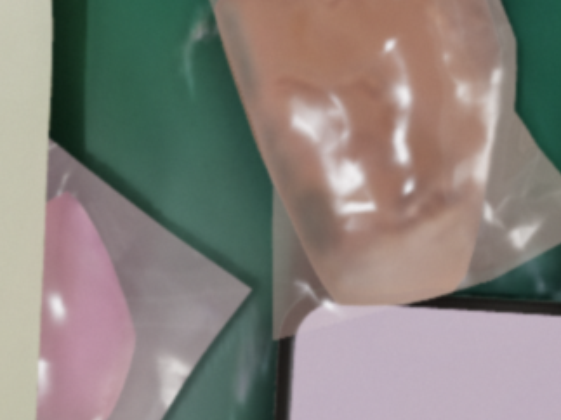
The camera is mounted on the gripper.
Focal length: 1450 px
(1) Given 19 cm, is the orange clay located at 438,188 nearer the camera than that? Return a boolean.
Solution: False
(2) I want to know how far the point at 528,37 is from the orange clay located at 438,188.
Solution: Approx. 4.6 cm.
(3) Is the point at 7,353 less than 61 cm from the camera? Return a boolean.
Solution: True
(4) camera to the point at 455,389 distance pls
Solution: Approx. 26.8 cm.
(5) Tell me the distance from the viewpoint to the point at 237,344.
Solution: Approx. 27.8 cm.
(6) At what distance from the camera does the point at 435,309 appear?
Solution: Approx. 26.9 cm.
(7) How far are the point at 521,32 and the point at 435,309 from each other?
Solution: Approx. 5.7 cm.
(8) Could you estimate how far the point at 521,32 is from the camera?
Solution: Approx. 28.0 cm.
